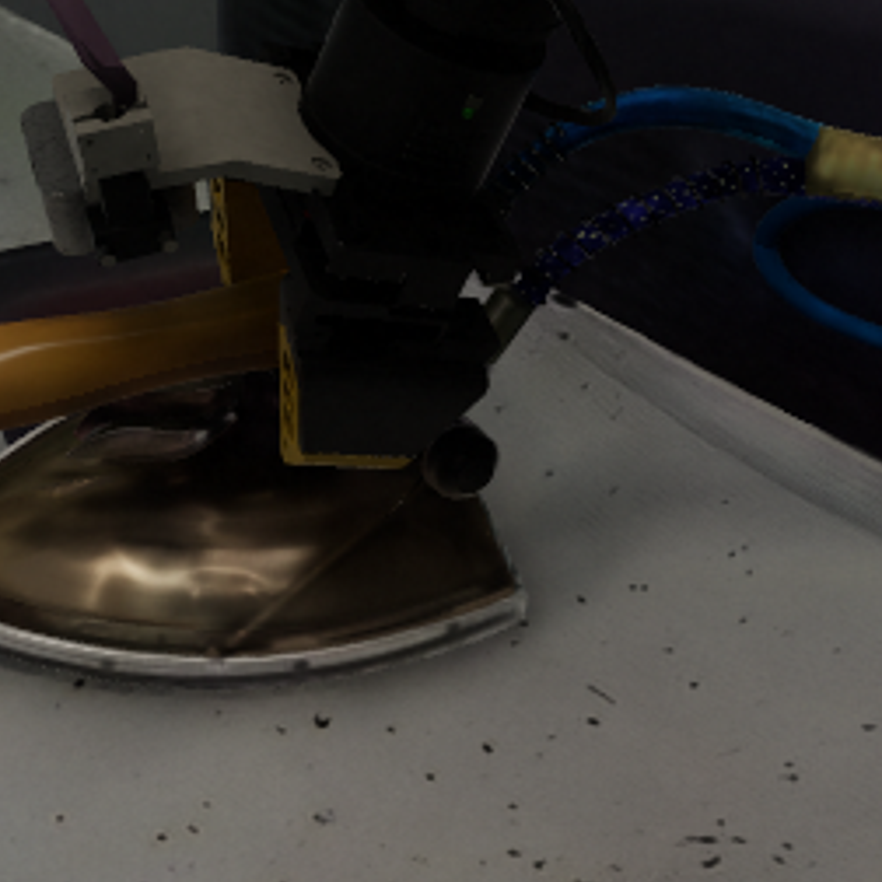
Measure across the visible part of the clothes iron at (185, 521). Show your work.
True size ≈ 12.8 cm
Edge pixels: (145, 304), (217, 689)
Size in the image = √((217 - 145)² + (689 - 304)²) = 392 px
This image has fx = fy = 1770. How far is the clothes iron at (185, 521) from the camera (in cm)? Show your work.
Distance from the camera = focal length · true size / size in the image = 1770 · 12.8 / 392 = 57.8 cm
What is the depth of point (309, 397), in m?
0.490
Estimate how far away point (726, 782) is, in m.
0.555
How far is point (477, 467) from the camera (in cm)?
56.5
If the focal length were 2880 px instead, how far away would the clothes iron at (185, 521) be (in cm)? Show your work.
Distance from the camera = focal length · true size / size in the image = 2880 · 12.8 / 392 = 94.0 cm
